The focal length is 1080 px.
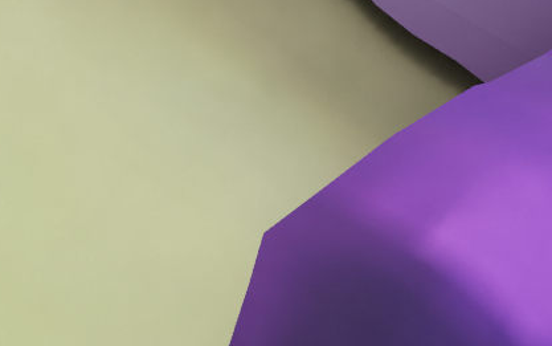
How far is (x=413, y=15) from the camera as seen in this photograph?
157mm

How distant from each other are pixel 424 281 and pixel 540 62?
2.9 centimetres

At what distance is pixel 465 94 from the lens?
10.2cm

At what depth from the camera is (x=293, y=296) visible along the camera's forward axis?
95 mm

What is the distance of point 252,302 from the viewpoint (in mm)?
96

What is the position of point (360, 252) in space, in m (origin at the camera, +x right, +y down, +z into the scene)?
(0.007, 0.007, 0.095)

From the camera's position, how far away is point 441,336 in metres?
0.09

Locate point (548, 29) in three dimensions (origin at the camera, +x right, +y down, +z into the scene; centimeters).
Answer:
(4.0, -2.1, 15.6)

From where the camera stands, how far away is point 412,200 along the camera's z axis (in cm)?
9.6

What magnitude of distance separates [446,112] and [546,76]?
0.041ft

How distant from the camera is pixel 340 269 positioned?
0.310 feet

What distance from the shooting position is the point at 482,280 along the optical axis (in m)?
0.09

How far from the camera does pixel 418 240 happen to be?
94 mm

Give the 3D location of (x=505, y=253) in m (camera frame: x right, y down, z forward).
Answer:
(0.020, 0.007, 0.092)
